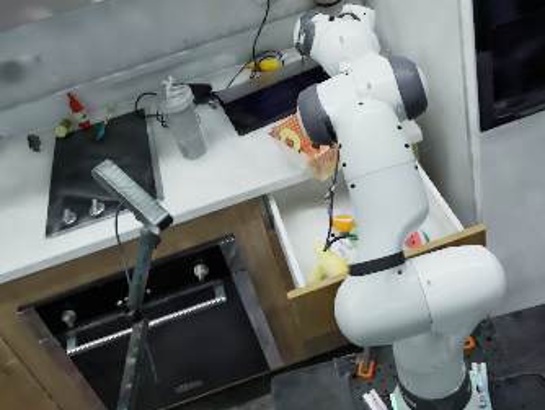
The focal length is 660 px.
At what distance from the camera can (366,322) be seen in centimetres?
94.4

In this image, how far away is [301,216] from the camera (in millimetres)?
1768

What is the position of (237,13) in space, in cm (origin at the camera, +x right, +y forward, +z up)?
(-11.0, 201.2, 59.7)

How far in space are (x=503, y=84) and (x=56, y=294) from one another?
4.041 feet

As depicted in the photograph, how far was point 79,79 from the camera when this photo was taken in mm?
2035

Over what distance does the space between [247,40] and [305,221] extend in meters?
0.667

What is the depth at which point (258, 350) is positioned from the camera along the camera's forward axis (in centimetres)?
204.3

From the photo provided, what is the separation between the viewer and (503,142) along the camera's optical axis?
5.019 feet

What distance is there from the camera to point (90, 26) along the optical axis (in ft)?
6.353

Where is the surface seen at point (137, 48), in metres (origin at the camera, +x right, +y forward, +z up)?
(-0.418, 2.012, 0.487)

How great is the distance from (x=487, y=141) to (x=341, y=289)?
28.44 inches

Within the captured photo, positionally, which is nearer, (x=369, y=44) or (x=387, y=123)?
(x=387, y=123)

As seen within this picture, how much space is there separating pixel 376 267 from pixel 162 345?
1.132 meters

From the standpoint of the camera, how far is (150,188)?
173.8cm

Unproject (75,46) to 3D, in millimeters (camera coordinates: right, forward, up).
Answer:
(-595, 1965, 480)

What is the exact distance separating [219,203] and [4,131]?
0.858 m

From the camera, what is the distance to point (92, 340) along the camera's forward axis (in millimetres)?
1849

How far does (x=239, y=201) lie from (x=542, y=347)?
2.523 ft

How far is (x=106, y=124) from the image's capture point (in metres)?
2.013
